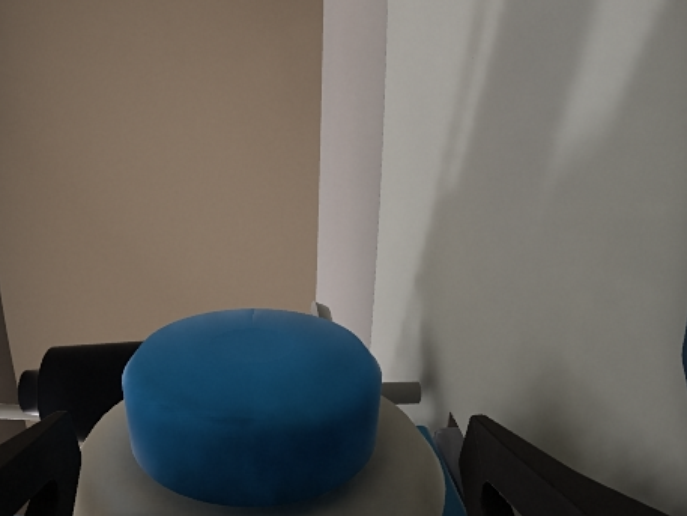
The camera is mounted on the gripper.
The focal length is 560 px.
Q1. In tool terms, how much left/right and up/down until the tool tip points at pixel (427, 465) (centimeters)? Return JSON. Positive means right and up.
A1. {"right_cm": 3.8, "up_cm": -1.9}

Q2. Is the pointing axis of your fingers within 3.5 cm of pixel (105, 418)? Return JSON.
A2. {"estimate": false}

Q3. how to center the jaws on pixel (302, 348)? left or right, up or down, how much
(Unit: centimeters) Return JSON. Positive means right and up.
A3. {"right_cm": 0.8, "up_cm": 0.8}

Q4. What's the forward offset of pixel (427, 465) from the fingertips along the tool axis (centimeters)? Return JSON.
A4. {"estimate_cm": 0.9}

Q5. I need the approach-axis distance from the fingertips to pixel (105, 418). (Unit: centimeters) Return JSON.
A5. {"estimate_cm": 2.9}

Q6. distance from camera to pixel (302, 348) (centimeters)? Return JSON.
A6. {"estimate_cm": 13.1}

